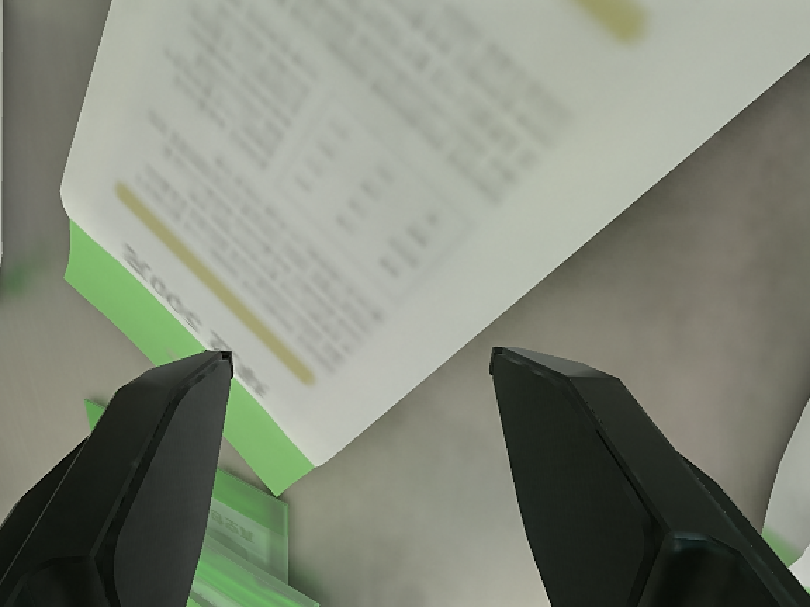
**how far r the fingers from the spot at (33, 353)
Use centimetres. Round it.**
I estimate 28cm.

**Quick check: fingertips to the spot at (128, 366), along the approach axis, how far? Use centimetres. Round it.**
Close to 14cm.

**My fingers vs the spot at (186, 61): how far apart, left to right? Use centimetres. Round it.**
5cm left, more or less.

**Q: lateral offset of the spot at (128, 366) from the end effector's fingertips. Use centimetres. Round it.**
11cm left, more or less.

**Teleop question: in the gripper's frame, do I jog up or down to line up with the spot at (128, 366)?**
In the end effector's frame, pointing straight at the spot at (128, 366) requires the gripper to move down.

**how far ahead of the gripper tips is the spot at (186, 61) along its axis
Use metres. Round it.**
0.07m forward.

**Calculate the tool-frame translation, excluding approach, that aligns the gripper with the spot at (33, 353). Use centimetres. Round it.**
It's 19cm left and 11cm down in the gripper's frame.

